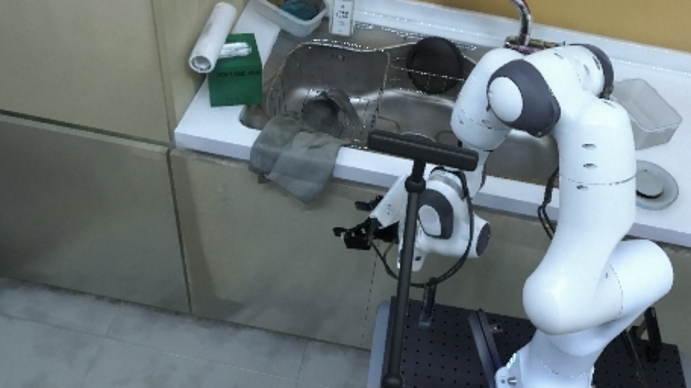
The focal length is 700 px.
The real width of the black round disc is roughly 16 cm.
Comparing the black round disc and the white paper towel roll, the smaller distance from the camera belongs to the white paper towel roll.
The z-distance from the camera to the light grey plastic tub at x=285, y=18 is 187 cm.
